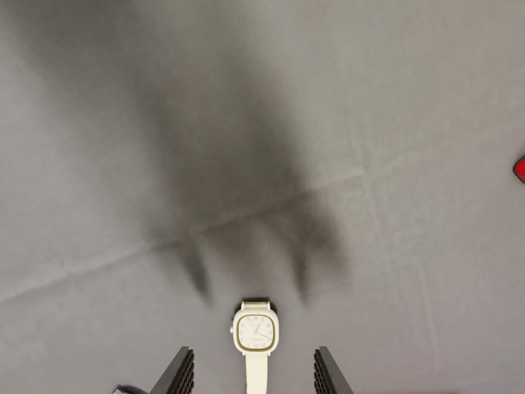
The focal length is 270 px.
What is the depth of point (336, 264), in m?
0.201
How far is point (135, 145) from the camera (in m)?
0.174
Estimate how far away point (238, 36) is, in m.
0.155
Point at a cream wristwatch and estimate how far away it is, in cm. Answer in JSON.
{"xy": [253, 342], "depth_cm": 20.1}
